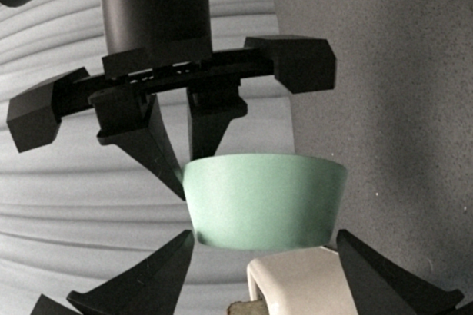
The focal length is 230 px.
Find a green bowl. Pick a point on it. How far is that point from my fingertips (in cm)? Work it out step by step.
Where the fingertips would meet: pixel (265, 236), depth ≈ 12.5 cm
Green bowl: pixel (311, 199), depth ≈ 11.0 cm
Ahead = object depth - fingertip depth = 11.0 - 12.5 = -1.5 cm
Right of the fingertips ≈ 2.3 cm
Down from the fingertips ≈ -2.5 cm
Straight-line distance = √(ahead² + right² + down²) = √((-1.5)² + 2.3² + (-2.5)²) = 3.7 cm
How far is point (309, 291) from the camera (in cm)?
26.4
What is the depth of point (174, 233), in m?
0.516
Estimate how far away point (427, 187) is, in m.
0.204
